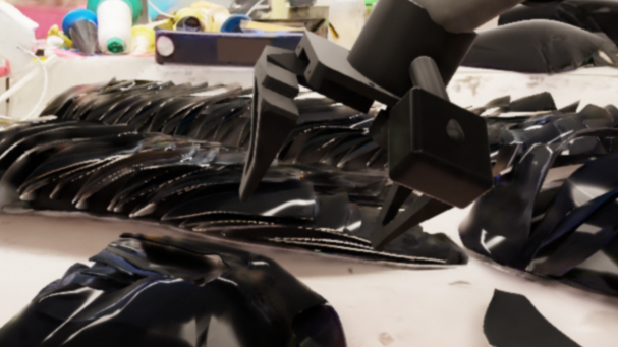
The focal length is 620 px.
Operator: Which of the two, the spot at x=285, y=108 or the spot at x=564, y=33, is further from the camera? Answer in JSON.
Robot: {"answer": "spot at x=564, y=33"}
Operator: Which of the two, the spot at x=167, y=105 or the spot at x=25, y=76, is further from the camera? Answer in JSON.
Robot: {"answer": "spot at x=25, y=76"}
Operator: Which of the two, the spot at x=67, y=295 or the spot at x=150, y=104, is further from the camera? Answer in JSON.
Robot: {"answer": "spot at x=150, y=104"}
Operator: Measure how far the spot at x=150, y=104 and the spot at x=67, y=295 are from each other. Answer in centimeters. Answer in JSON.
Robot: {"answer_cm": 48.2}
